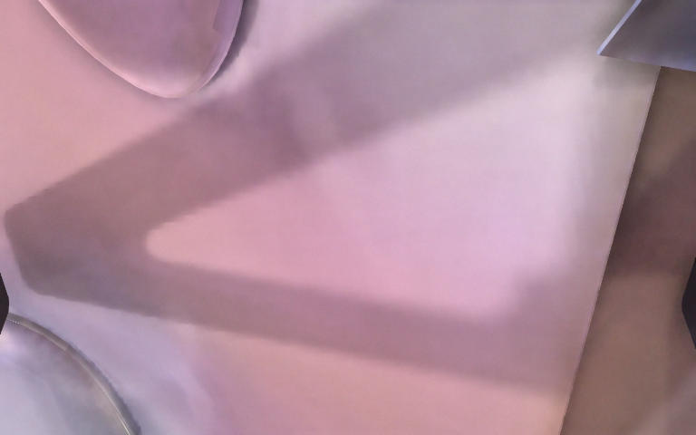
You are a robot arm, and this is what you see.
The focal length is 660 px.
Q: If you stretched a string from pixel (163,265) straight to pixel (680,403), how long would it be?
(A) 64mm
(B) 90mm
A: B
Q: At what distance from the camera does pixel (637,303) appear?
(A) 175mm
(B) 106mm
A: B
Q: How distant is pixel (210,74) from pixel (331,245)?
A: 25mm.
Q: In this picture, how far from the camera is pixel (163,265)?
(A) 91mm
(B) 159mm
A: A
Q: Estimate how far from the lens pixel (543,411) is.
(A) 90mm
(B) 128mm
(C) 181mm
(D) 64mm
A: A
